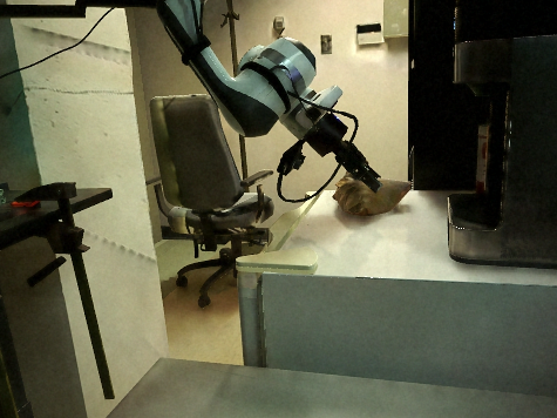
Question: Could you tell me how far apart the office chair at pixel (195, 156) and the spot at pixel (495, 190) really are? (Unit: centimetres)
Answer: 150.9 centimetres

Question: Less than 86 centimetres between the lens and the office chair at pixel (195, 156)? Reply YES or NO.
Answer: NO

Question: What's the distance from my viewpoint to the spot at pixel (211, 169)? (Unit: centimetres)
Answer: 203.6 centimetres

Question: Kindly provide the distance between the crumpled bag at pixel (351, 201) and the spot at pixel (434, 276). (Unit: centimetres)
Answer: 30.9 centimetres

